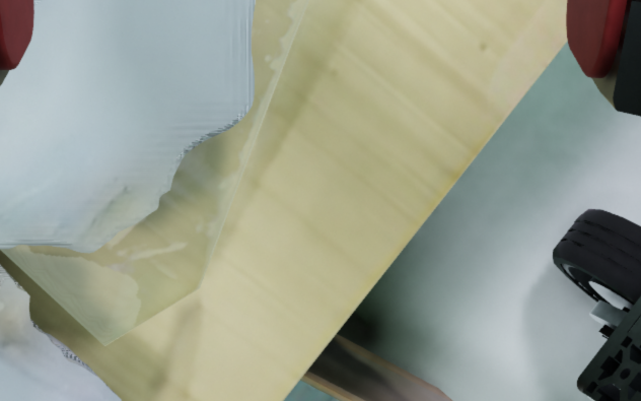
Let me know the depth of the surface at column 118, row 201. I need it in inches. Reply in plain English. It's 10.2in away.
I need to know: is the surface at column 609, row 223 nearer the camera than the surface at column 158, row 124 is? No
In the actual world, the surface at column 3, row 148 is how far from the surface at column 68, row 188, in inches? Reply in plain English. I'd say 0.8in.
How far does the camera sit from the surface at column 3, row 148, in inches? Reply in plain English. 9.6in from the camera.
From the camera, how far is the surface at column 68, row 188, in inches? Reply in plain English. The depth is 9.9in.
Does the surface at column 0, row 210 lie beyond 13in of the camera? No
